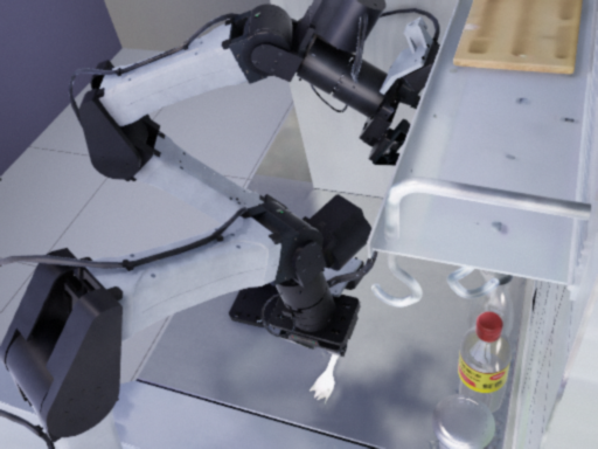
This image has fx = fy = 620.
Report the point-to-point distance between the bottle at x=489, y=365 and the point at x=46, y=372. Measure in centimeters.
about 48.3 centimeters
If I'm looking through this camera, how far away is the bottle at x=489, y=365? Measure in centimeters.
about 71.9 centimeters
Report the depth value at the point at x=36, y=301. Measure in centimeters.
about 50.5 centimeters
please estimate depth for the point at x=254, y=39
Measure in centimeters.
about 68.9 centimeters
